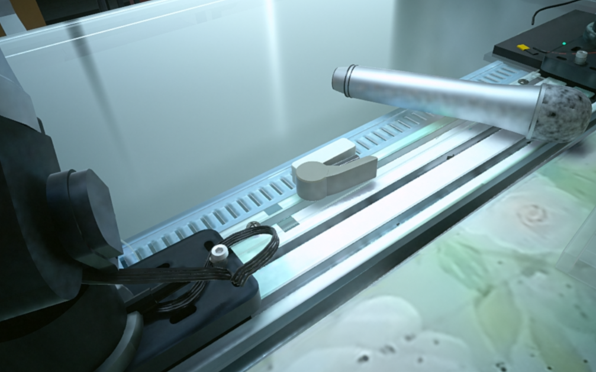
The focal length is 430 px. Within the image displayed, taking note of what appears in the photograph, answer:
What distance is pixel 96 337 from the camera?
0.676ft

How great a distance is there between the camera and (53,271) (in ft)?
0.49

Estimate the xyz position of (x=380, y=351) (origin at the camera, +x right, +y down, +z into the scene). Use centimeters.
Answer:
(4.7, 9.4, 24.5)

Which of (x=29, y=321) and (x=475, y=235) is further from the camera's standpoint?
(x=475, y=235)

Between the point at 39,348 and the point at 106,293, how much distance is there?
36 mm

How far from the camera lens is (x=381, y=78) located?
42.4 centimetres

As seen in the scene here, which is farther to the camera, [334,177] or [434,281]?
[334,177]

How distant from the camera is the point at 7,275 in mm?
134

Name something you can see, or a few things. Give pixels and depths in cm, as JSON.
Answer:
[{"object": "silver microphone", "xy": [531, 116], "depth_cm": 36.7}]

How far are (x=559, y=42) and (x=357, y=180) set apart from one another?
0.36 m

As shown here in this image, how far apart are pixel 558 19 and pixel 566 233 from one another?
0.40 meters

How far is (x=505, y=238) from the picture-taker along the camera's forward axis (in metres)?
0.30

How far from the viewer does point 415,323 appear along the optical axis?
25.7 cm

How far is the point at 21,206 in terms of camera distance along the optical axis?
5.42 inches

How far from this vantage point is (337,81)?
0.45m

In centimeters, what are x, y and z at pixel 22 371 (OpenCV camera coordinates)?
(-12.3, 8.3, 19.0)

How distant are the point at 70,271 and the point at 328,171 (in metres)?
0.21

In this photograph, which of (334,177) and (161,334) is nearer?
(161,334)
